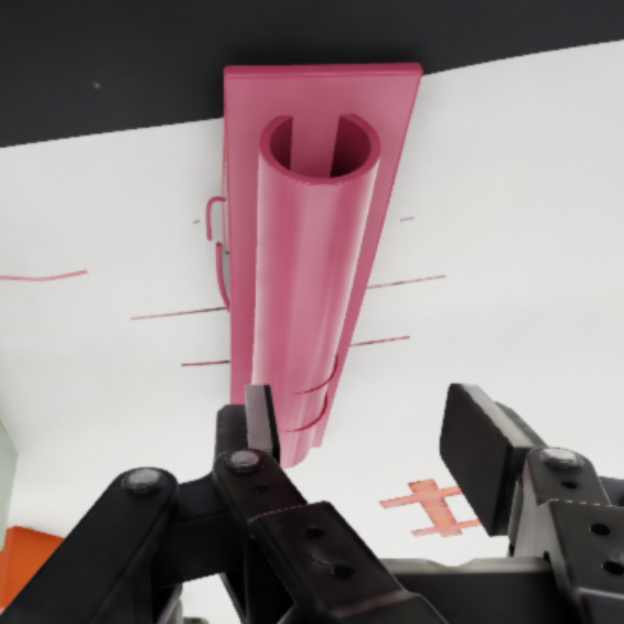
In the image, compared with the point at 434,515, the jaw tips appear higher.
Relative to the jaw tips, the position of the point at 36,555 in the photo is lower.
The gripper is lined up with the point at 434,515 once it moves 4 inches to the right and 7 inches down.
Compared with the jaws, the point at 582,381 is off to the right.
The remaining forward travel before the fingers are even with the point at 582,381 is 4 inches.
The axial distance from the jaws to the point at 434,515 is 7 inches.
